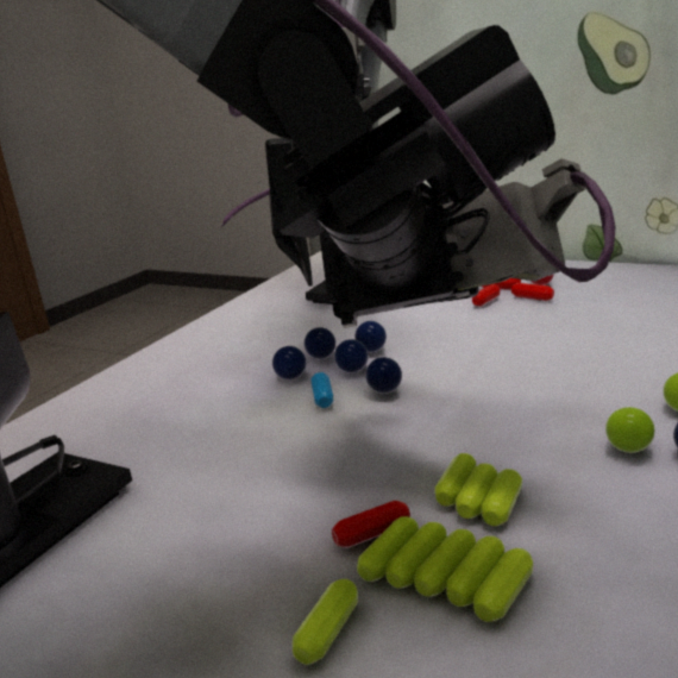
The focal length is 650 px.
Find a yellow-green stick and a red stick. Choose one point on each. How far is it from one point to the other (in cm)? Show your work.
Yellow-green stick: at (500, 488), depth: about 42.8 cm
Red stick: at (364, 522), depth: about 40.7 cm
Gap in the image plane: about 9.2 cm
Depth gap = 42.8 - 40.7 = 2.1 cm
Distance = sqrt(gap in the image plane^2 + depth gap^2) = sqrt(9.2^2 + 2.1^2) = 9.4 cm
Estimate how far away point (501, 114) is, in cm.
32.0
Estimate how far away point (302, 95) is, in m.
0.295
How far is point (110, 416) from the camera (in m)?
0.597
